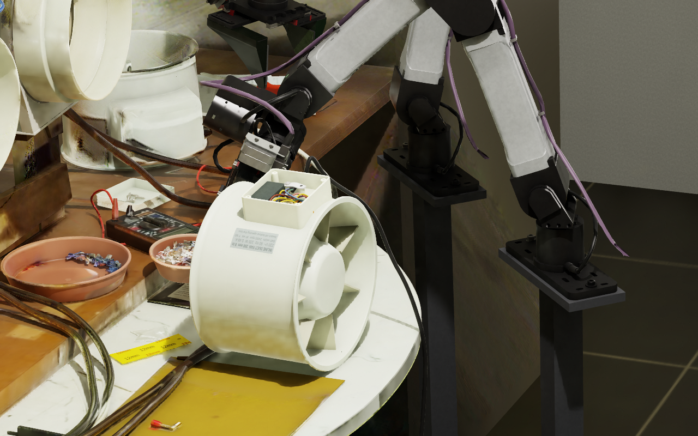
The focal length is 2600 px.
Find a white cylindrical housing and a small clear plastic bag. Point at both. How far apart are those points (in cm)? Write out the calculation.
White cylindrical housing: pixel (307, 277), depth ≈ 306.5 cm
Small clear plastic bag: pixel (158, 331), depth ≈ 324.6 cm
Difference in the image plane ≈ 20.2 cm
Depth difference = 324.6 − 306.5 = 18.1 cm
Straight-line distance = √(difference in the image plane² + depth difference²) = √(20.2² + 18.1²) = 27.1 cm
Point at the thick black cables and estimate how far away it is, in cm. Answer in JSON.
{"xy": [115, 415], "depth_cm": 299.8}
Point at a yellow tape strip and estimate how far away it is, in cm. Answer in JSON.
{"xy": [174, 343], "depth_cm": 320.8}
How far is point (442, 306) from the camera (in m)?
3.802
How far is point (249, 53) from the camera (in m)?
3.598
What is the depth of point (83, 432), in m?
2.964
